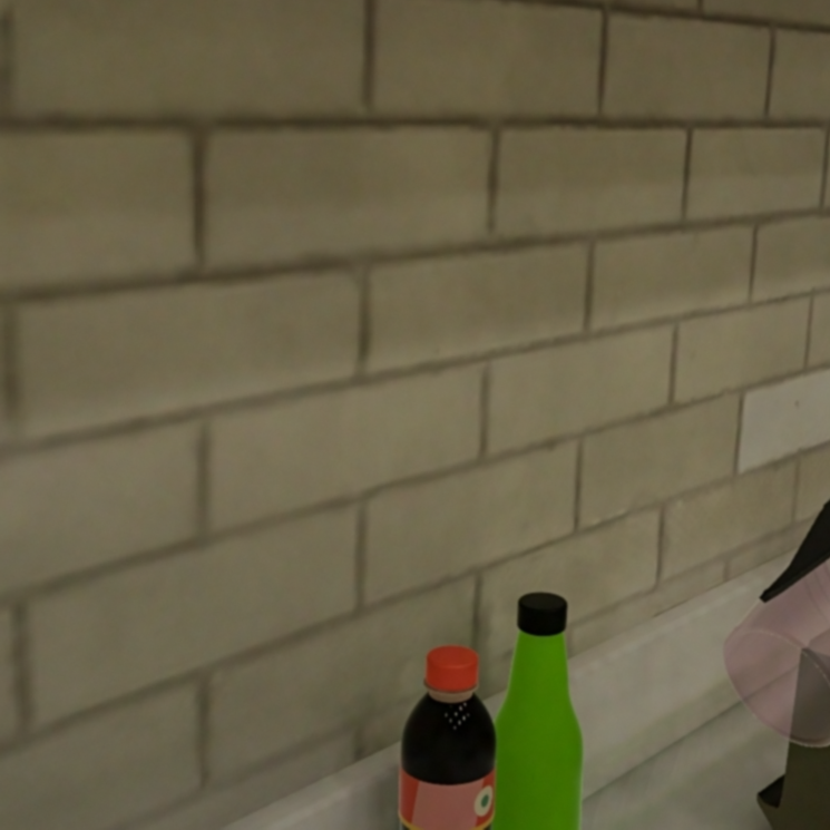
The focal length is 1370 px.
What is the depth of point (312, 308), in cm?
73.1
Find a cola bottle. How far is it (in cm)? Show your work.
Pixel: (462, 758)
Edges: (400, 753), (495, 756)
Apparent size = sqrt((495 - 400)^2 + (756 - 753)^2) = 95 px
True size: about 5.4 cm
Depth = focal length * true size / apparent size = 1370 * 5.4 / 95 = 77.9 cm
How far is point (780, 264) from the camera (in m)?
1.122
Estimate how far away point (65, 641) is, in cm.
64.9
